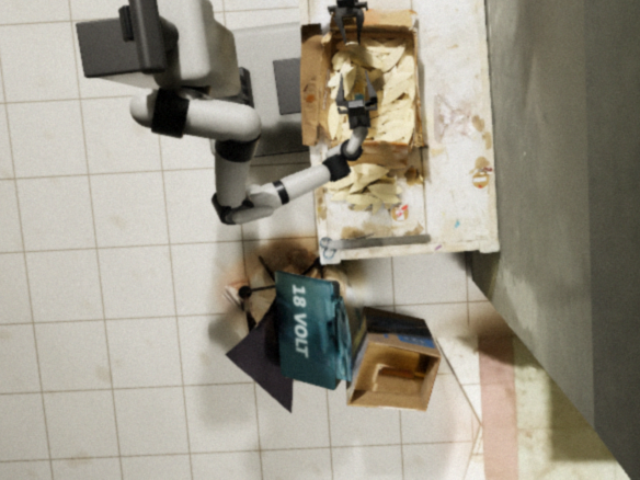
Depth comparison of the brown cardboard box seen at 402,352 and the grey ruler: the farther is the brown cardboard box.
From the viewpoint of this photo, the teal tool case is 7 ft away.
